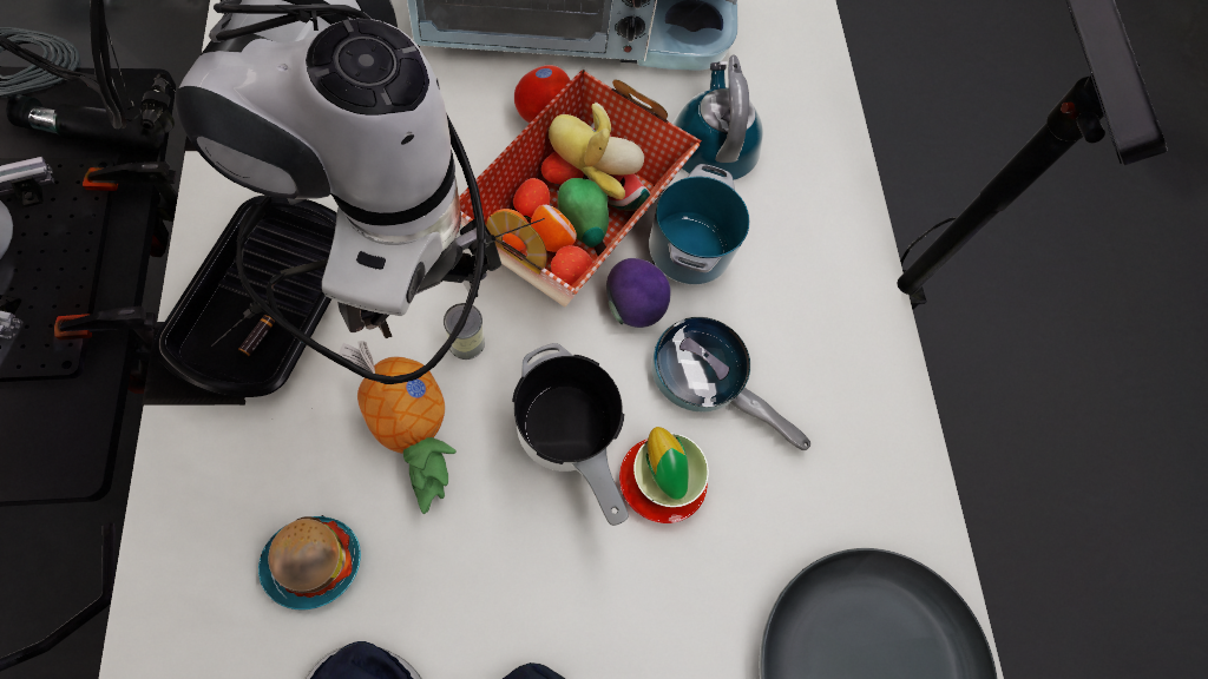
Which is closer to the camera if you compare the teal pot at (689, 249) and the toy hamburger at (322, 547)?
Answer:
the toy hamburger
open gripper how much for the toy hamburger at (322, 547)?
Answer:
Roughly 8 cm.
